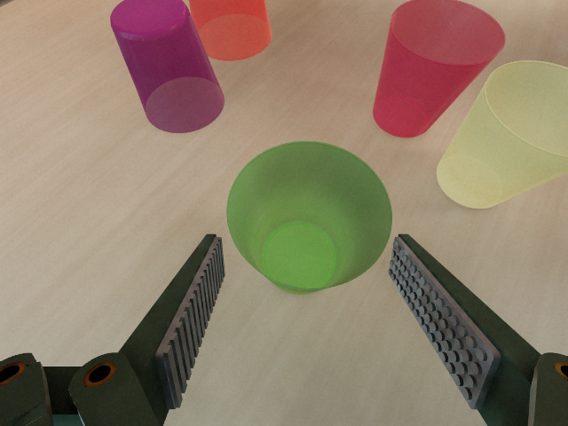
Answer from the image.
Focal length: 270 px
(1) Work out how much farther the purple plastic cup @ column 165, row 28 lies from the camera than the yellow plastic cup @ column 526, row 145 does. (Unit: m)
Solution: That's about 0.039 meters.
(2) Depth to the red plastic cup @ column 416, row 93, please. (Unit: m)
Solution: I'd estimate 0.202 meters.
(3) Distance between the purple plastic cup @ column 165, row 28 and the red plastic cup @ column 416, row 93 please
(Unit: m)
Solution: It's about 0.184 meters.
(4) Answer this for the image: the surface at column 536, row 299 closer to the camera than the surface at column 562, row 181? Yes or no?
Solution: yes
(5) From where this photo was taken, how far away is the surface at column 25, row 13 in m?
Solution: Roughly 0.337 meters.
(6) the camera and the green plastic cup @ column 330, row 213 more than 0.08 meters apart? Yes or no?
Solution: yes
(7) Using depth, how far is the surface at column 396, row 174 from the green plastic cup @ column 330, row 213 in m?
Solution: That's roughly 0.086 meters.
